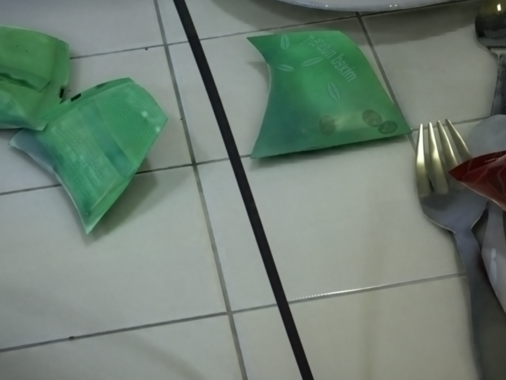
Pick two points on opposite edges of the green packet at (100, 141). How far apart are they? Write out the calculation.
True size ≈ 6.3 cm
Edge pixels: (57, 179), (152, 96)
Size in the image = √((152 - 57)² + (179 - 96)²) = 126 px
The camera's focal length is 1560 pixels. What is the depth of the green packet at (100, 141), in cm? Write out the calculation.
Depth = focal length × true size / size in the image = 1560 × 6.3 / 126 = 78.0 cm
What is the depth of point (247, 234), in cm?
75.2
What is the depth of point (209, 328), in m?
0.703
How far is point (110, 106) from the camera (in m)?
0.784
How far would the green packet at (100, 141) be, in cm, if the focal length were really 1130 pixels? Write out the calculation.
Depth = focal length × true size / size in the image = 1130 × 6.3 / 126 = 56.5 cm
